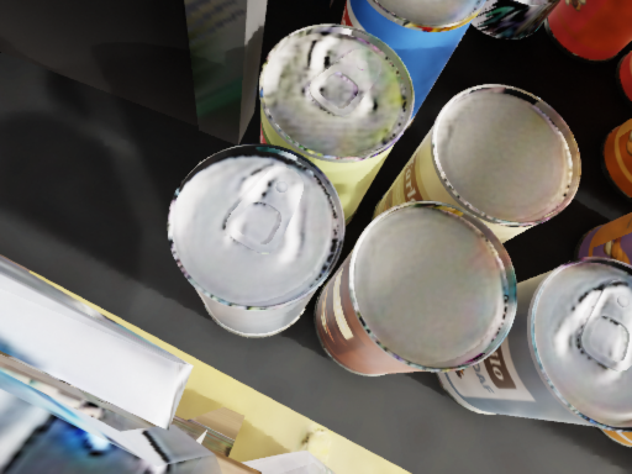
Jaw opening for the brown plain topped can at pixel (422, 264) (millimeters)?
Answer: 53
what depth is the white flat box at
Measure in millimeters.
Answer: 132
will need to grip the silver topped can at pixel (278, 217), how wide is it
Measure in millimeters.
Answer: 53
